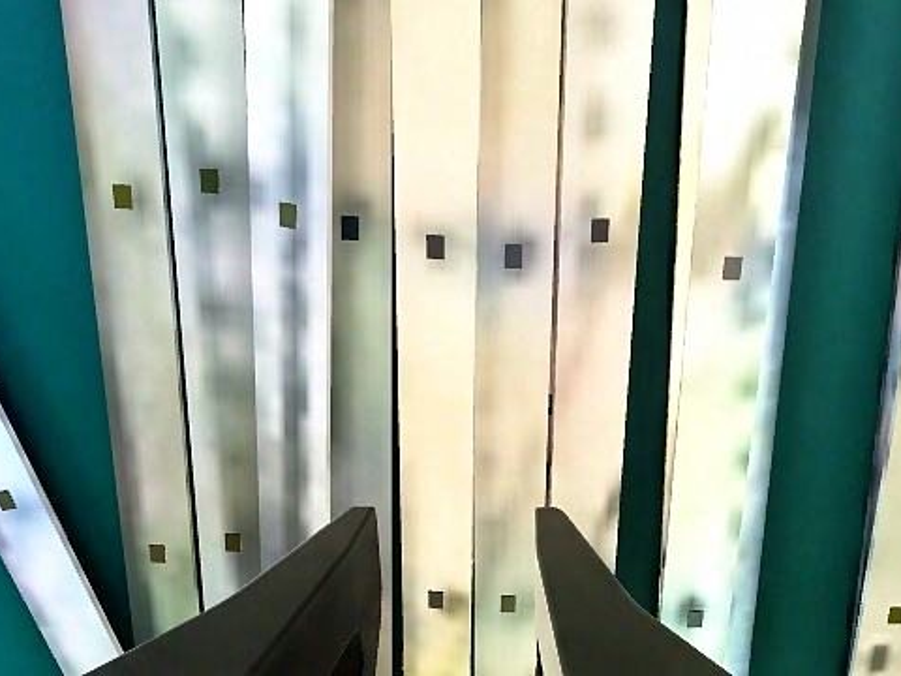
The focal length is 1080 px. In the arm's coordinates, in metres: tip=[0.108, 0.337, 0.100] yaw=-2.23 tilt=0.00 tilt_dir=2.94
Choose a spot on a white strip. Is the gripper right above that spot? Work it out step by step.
White strip: pixel (49, 590)
Where the gripper would land: (461, 504)
Gap right in the image ≈ -0.056 m
Gap up in the image ≈ -0.016 m
Image right, in the arm's axes = (cos(yaw), sin(yaw)) = (cos(-2.23), sin(-2.23)) = (-0.612, -0.790)
Image up, in the arm's axes = (-sin(yaw), cos(yaw)) = (0.790, -0.612)
Move = gap right · image right + gap up · image up = -0.056 · (-0.612, -0.790) + (-0.016) · (0.790, -0.612) = (0.022, 0.054) m
New position = tip + move = (0.108, 0.337) + (0.022, 0.054) = (0.130, 0.391) m
Length of the move = √(0.022² + 0.054²) = 0.058 m
Lined up (within 0.02 m)? 0.058 ≥ 0.02, so no
